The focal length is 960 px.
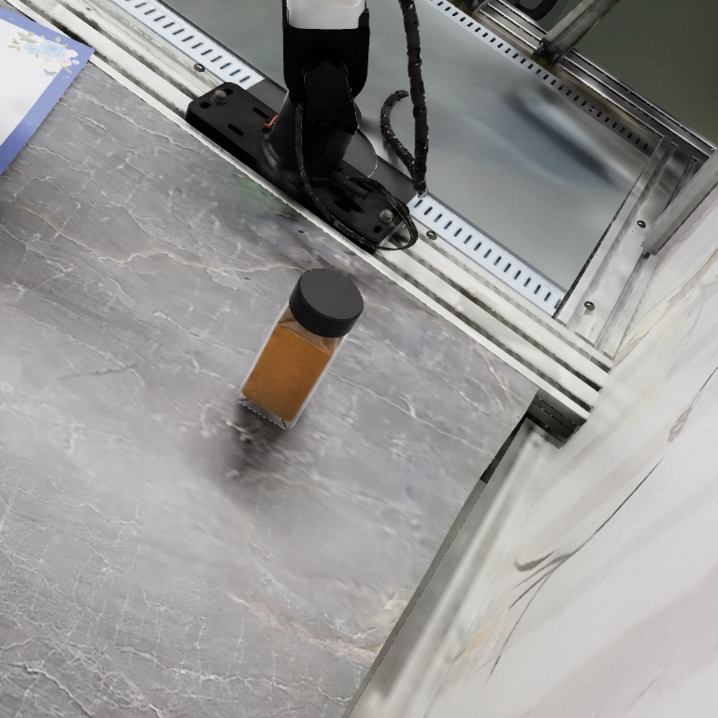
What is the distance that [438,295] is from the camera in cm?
80.1

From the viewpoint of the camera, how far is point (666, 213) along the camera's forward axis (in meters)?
0.948

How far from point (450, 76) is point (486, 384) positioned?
43.3 centimetres

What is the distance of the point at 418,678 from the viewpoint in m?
0.602

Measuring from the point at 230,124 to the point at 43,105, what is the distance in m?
0.152

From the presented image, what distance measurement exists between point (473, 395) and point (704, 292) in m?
0.187

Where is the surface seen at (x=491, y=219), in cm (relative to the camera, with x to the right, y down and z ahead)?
(12.3, -13.0, 89.5)

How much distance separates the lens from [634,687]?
0.355 metres

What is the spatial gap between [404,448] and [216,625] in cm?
20.0

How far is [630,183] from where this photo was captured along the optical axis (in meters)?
1.051

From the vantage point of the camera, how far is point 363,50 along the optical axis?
71.2 centimetres

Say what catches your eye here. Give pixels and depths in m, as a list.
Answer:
- spice jar (289,351): 0.596 m

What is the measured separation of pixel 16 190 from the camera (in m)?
0.685

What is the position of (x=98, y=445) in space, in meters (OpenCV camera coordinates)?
(-0.157, 0.052, 0.578)

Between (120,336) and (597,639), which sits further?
(120,336)

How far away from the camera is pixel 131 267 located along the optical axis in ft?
2.237

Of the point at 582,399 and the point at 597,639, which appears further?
the point at 582,399
